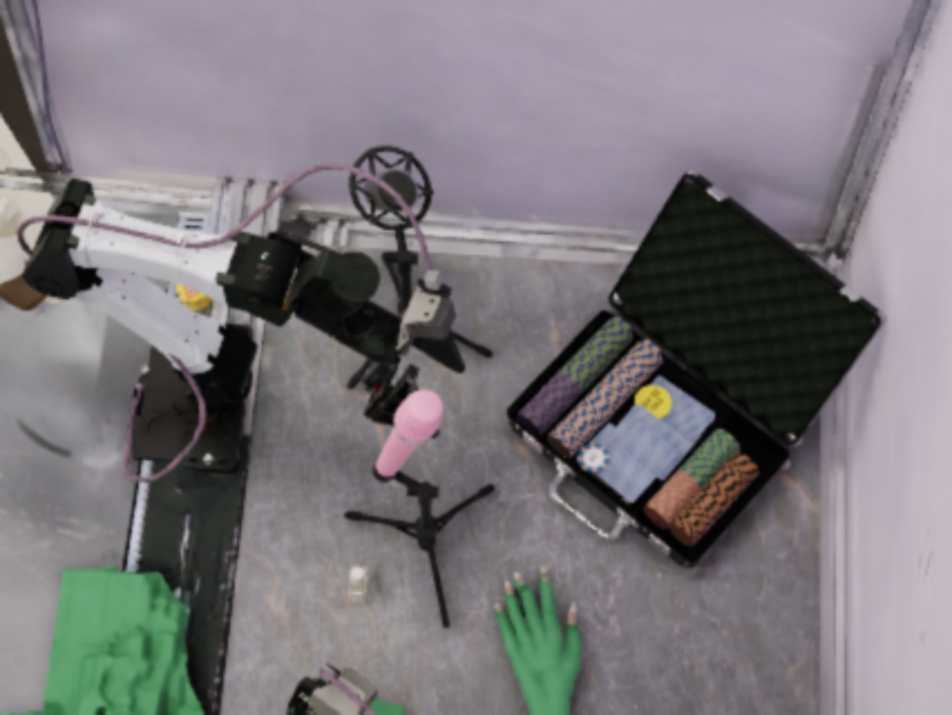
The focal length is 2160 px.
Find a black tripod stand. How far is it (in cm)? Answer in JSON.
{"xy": [427, 526], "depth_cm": 254.2}
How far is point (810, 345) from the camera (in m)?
2.582
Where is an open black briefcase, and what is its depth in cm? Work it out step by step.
Pixel: (785, 338)
Opposite edges: (646, 235), (840, 382)
Apparent size = √((840 − 646)² + (382 − 235)²) = 243 px
Physical size ≈ 30.1 cm
Distance from the camera = focal length × physical size ÷ apparent size = 2160 × 30.1 ÷ 243 = 267.6 cm
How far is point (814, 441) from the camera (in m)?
2.686
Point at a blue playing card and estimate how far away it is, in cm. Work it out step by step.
Pixel: (633, 459)
Opposite edges: (612, 488), (658, 436)
Apparent size = √((658 − 612)² + (488 − 436)²) = 69 px
Physical size ≈ 8.8 cm
Distance from the camera = focal length × physical size ÷ apparent size = 2160 × 8.8 ÷ 69 = 275.5 cm
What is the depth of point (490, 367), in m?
2.725
